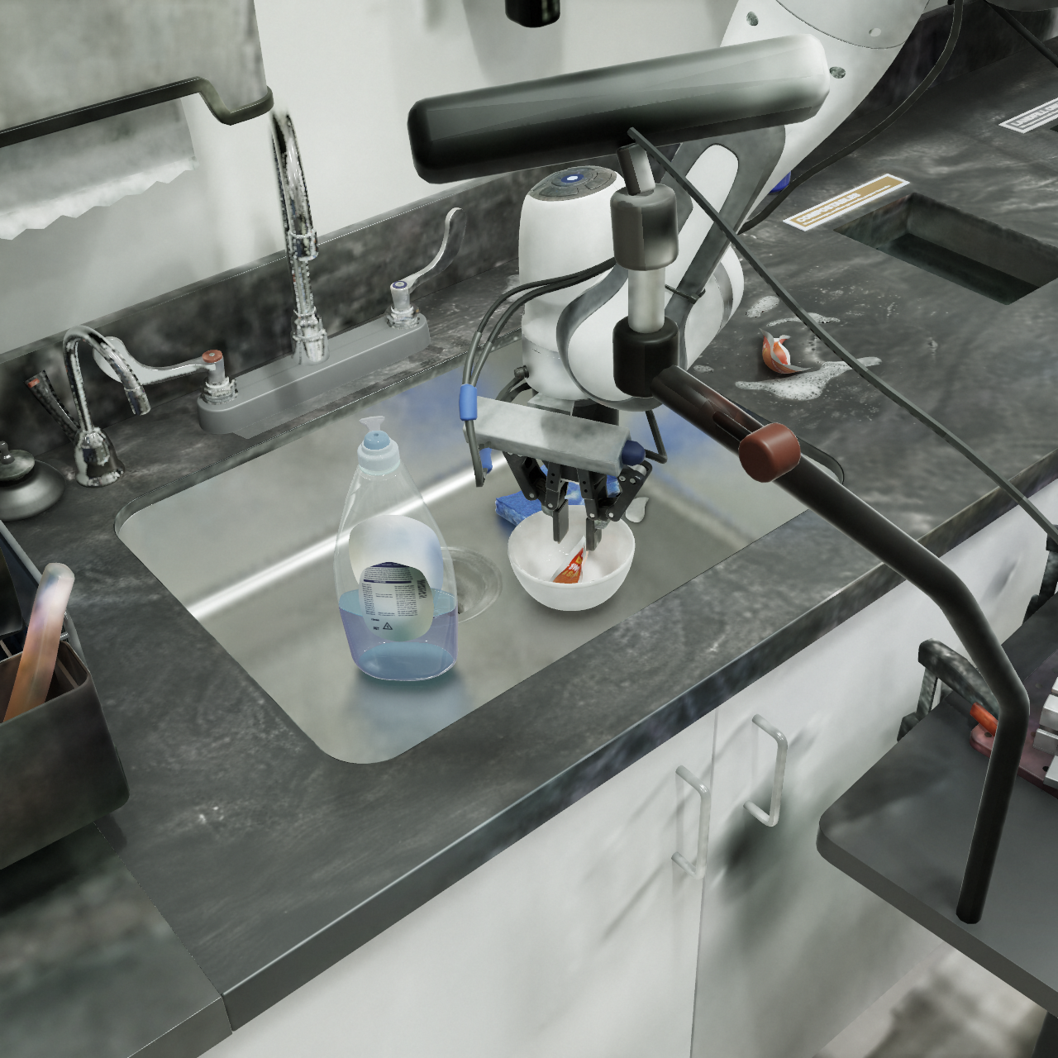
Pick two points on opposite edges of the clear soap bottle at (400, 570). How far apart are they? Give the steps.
True size ≈ 10.3 cm
Opposite edges: (334, 580), (452, 563)
Size in pixels = sqrt((452 - 334)^2 + (580 - 563)^2) = 119 px
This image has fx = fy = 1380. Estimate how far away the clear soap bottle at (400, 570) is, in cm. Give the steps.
Distance = focal length * true size / size in pixels = 1380 * 10.3 / 119 = 119.4 cm
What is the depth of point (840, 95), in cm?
88.7
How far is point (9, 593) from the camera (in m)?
0.847
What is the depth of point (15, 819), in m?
0.811
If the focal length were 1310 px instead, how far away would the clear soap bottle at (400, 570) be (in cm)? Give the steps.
Distance = focal length * true size / size in pixels = 1310 * 10.3 / 119 = 113.4 cm
